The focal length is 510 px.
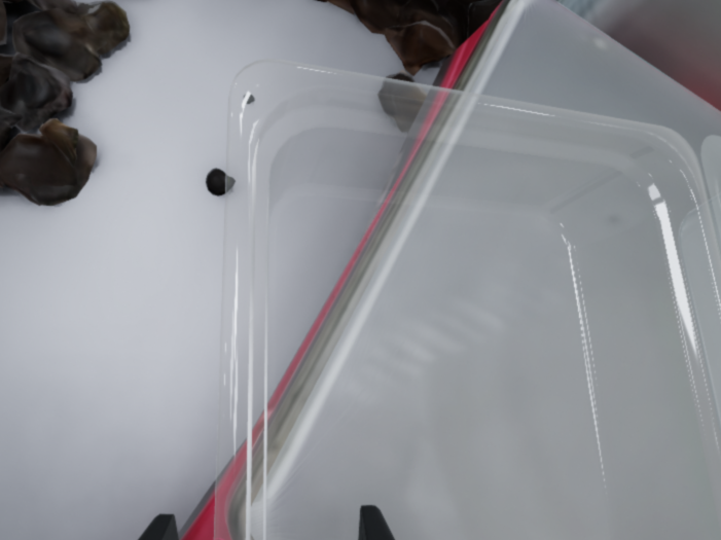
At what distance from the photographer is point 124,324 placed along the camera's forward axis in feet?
0.734

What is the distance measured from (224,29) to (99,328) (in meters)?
0.173

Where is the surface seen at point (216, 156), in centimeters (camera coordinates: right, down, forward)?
(-7.5, -5.8, 25.4)

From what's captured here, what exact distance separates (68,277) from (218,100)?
117 millimetres

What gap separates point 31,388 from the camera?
0.206 m

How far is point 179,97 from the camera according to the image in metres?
0.253

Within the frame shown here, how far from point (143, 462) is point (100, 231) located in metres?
0.105

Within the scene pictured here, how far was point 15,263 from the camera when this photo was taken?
8.37 inches

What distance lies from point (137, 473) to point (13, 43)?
0.208 metres

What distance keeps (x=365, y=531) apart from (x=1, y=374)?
0.190 meters

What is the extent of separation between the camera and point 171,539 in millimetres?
94

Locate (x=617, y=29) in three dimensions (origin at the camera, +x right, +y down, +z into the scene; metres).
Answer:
(0.123, -0.118, 0.257)

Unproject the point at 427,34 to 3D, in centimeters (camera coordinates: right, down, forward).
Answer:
(3.8, -13.9, 30.0)

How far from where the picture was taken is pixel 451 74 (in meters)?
0.226

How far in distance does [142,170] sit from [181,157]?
0.066 ft

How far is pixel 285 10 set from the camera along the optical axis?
0.286m

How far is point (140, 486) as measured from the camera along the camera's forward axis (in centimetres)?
21.4

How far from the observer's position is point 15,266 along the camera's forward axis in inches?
8.36
